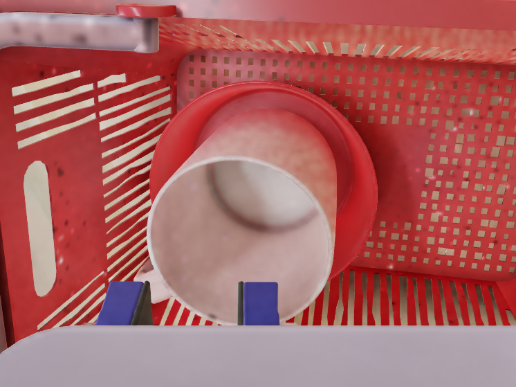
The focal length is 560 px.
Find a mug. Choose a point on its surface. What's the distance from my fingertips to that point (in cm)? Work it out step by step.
Where the fingertips would meet: at (195, 306), depth ≈ 17.4 cm
Mug: at (270, 176), depth ≈ 32.3 cm
Forward = object depth − fingertip depth = 32.3 − 17.4 = 14.9 cm
Right of the fingertips ≈ 3.1 cm
Down from the fingertips ≈ -4.0 cm
Straight-line distance = √(forward² + right² + down²) = √(14.9² + 3.1² + (-4.0)²) = 15.7 cm
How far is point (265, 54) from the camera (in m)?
0.311
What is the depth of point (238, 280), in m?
0.280
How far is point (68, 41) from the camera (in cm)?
17.1
